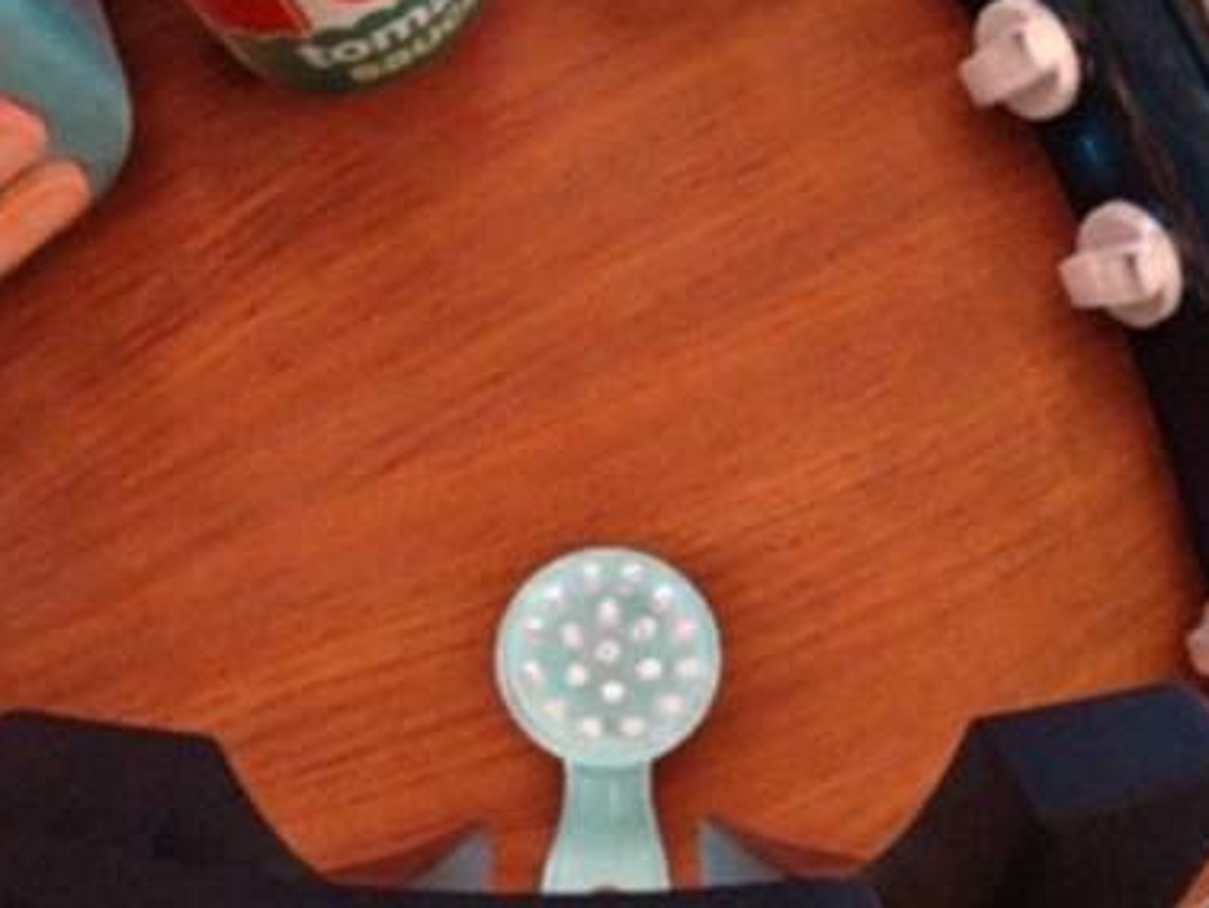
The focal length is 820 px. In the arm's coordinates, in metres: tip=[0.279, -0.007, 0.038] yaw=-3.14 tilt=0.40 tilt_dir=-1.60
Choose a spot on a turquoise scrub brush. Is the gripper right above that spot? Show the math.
Turquoise scrub brush: at (610, 675)
Spot straight below the gripper: (593, 818)
Gap right in the picture ≈ 0.003 m
Gap up in the picture ≈ 0.034 m
Picture right, in the arm's axes = (cos(yaw), sin(yaw)) = (cos(-3.14), sin(-3.14)) = (-1.000, -0.002)
Picture up, in the arm's axes = (-sin(yaw), cos(yaw)) = (0.002, -1.000)
Move = gap right × picture right + gap up × picture up = 0.003 × (-1.000, -0.002) + 0.034 × (0.002, -1.000) = (-0.003, -0.034) m
Target = tip + move = (0.279, -0.007) + (-0.003, -0.034) = (0.276, -0.041) m
Distance to move = √((-0.003)² + (-0.034)²) = 0.034 m
Lined up (within 0.02 m)? 0.034 ≥ 0.02, so no
